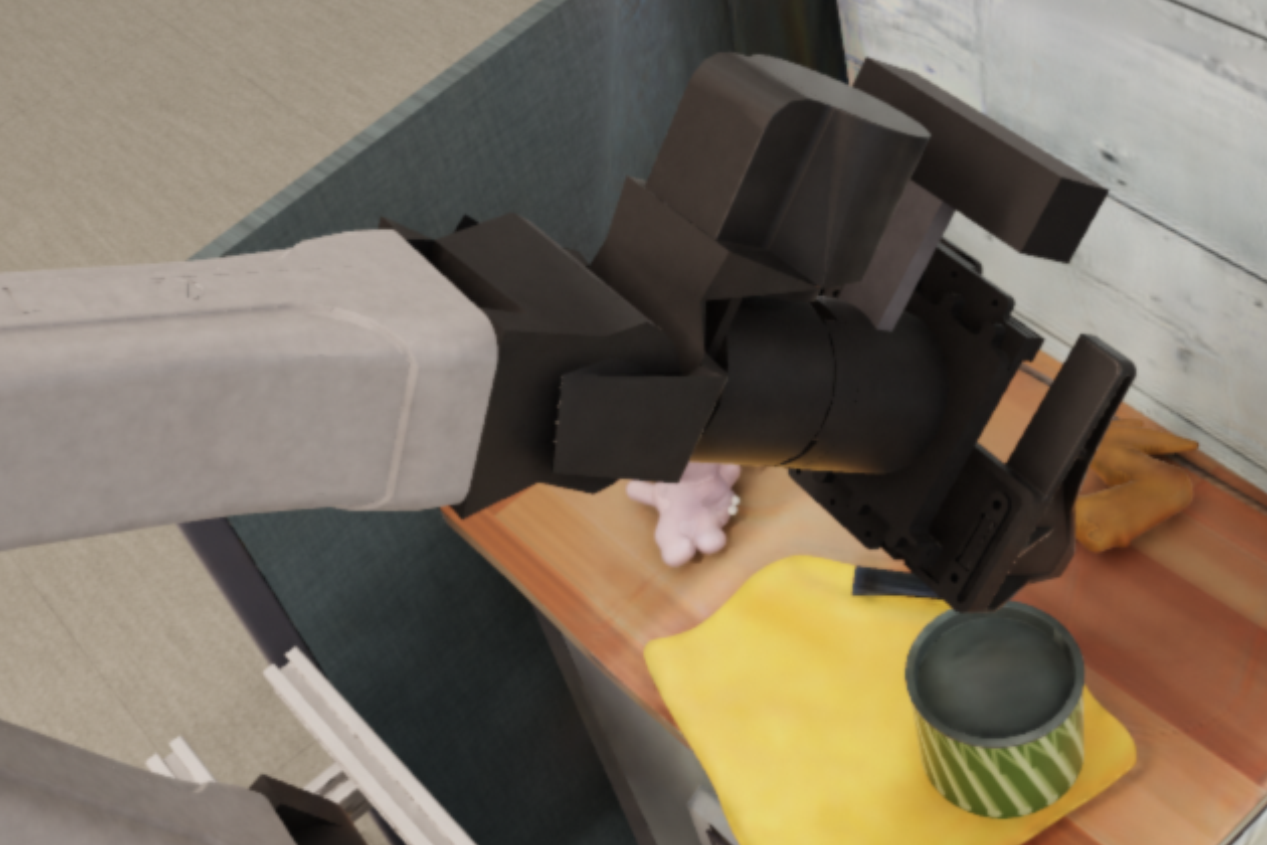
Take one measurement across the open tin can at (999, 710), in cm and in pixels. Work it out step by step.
Real size ≈ 6.4 cm
Endpoints: (915, 724), (1083, 697)
Apparent size = √((1083 − 915)² + (724 − 697)²) = 170 px
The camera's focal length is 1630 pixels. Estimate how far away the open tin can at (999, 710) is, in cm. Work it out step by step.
Depth = focal length × real size / apparent size = 1630 × 6.4 / 170 = 61.4 cm
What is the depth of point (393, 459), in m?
0.410
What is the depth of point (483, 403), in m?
0.413
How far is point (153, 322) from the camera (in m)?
0.371
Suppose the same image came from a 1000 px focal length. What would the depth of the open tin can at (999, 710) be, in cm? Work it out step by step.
Depth = focal length × real size / apparent size = 1000 × 6.4 / 170 = 37.6 cm
